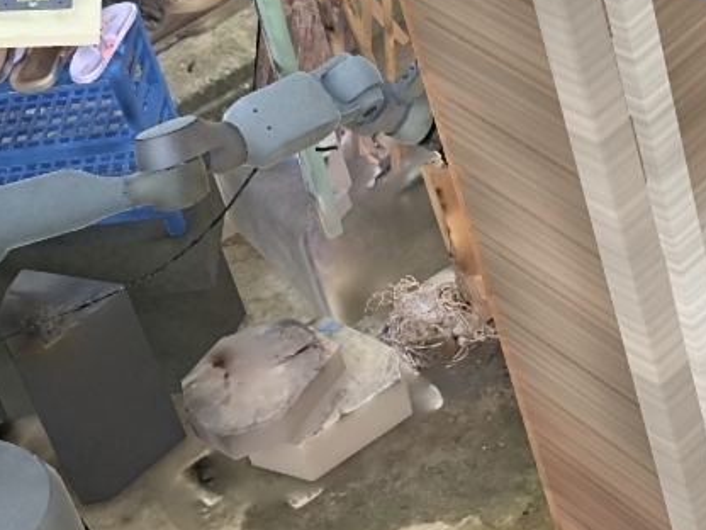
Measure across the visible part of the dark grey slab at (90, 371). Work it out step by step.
Real size ≈ 37.7 cm
Edges: (44, 271), (139, 475)
Apparent size = sqrt((139 - 44)^2 + (475 - 271)^2) = 225 px
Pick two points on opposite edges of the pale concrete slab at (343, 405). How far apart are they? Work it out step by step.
Real size ≈ 25.9 cm
Edges: (311, 480), (373, 338)
Apparent size = sqrt((373 - 311)^2 + (480 - 338)^2) = 155 px
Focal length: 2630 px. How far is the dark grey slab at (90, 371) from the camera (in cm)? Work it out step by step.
Distance = focal length * real size / apparent size = 2630 * 37.7 / 225 = 440.7 cm
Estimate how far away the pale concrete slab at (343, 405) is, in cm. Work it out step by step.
Distance = focal length * real size / apparent size = 2630 * 25.9 / 155 = 439.5 cm
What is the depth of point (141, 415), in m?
4.270
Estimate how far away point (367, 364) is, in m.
4.276
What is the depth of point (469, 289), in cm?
434.0
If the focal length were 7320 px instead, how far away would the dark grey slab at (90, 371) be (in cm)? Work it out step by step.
Distance = focal length * real size / apparent size = 7320 * 37.7 / 225 = 1226.5 cm
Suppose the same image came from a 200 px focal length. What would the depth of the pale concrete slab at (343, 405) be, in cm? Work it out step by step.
Distance = focal length * real size / apparent size = 200 * 25.9 / 155 = 33.4 cm
